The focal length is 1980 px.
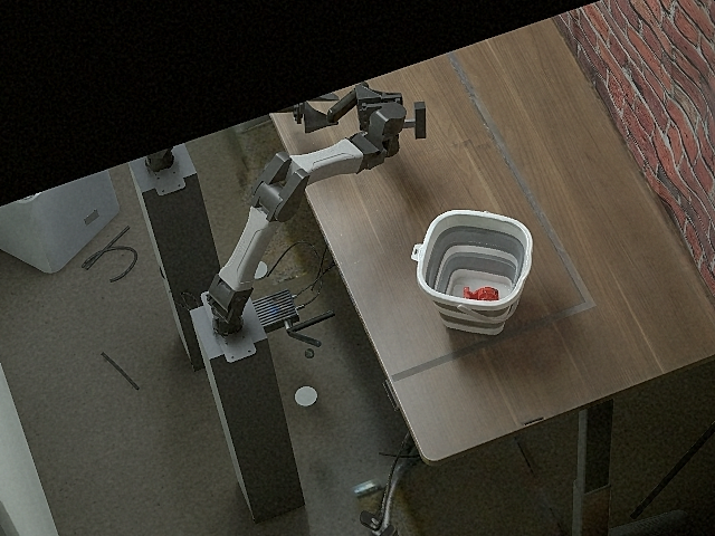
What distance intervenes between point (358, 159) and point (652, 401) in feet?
4.430

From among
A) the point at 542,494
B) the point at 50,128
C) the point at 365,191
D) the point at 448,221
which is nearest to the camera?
the point at 50,128

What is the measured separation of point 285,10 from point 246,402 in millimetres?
1898

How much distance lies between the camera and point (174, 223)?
486.0cm

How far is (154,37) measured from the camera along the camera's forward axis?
289.2 cm

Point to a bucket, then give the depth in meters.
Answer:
(476, 256), 4.451 meters

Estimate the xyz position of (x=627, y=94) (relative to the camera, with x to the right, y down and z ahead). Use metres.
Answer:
(0.623, -0.401, 4.572)

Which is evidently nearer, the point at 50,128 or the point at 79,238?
the point at 50,128

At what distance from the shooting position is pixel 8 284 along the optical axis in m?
5.643

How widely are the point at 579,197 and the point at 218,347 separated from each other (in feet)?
2.984

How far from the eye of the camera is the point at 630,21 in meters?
4.332

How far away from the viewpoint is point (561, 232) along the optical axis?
4556mm

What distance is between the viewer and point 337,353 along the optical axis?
5436 millimetres

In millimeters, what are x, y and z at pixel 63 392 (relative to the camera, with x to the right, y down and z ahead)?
(-808, 342, 5436)

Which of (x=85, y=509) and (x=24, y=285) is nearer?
(x=85, y=509)

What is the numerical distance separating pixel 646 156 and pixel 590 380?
0.568m

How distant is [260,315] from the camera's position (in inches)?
201.59

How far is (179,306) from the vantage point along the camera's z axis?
515.5cm
